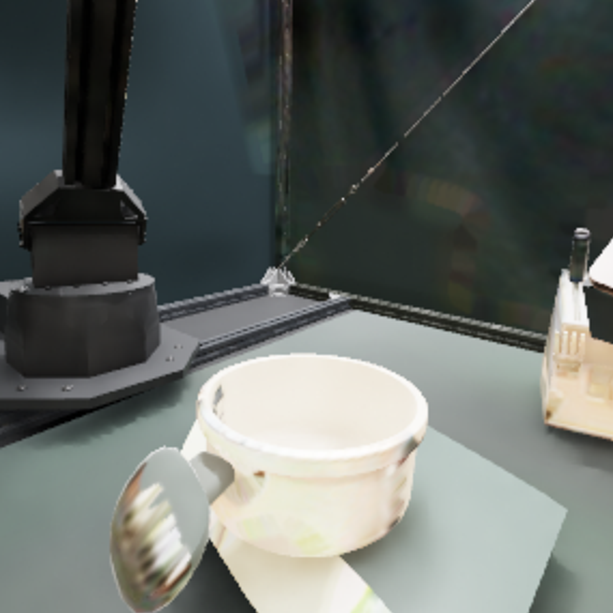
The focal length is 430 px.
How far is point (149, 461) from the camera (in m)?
0.193
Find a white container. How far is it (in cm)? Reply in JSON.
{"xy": [287, 420], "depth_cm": 29.9}
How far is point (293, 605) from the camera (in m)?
0.191
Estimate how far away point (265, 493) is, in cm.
19.0
